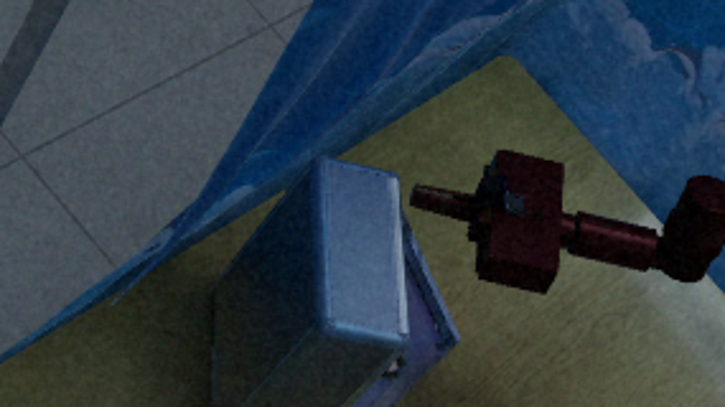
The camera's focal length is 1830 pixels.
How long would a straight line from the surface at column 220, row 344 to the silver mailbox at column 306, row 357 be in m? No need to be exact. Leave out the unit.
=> 0.2
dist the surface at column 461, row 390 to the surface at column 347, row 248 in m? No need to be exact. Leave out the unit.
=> 0.4
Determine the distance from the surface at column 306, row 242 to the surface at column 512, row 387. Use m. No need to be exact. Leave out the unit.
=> 0.5
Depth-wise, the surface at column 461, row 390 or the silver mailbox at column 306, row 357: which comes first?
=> silver mailbox at column 306, row 357
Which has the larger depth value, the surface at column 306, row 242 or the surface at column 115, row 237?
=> surface at column 115, row 237
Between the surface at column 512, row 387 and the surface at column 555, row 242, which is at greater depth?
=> surface at column 512, row 387
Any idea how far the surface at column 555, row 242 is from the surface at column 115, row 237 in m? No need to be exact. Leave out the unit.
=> 1.3
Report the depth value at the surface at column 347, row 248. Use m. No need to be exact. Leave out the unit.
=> 1.8
